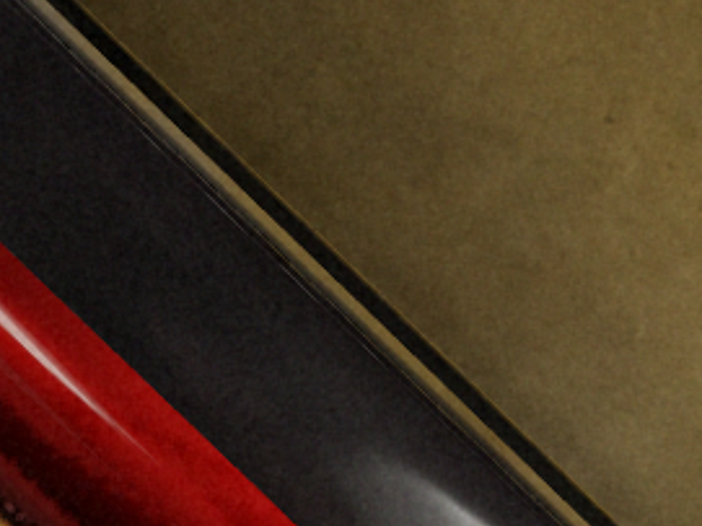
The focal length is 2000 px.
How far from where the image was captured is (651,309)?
430 millimetres

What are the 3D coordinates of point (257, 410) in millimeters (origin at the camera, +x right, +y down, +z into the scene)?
(-7, 11, 146)

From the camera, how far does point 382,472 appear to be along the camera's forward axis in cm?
14.6

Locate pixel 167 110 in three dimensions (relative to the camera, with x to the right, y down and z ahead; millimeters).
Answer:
(-36, -30, 396)

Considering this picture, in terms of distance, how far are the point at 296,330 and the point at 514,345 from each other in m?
0.29

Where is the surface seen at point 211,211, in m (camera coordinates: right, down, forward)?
(-0.010, -0.004, 0.146)

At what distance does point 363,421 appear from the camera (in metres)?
0.15

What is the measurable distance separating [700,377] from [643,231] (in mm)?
34

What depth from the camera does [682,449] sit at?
1.411ft

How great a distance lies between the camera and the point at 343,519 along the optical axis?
146 millimetres

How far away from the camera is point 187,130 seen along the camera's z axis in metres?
0.40

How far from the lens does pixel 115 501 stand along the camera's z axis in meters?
0.15

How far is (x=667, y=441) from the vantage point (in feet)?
1.41

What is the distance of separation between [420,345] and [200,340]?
0.830 feet

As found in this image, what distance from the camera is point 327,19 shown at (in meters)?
0.43
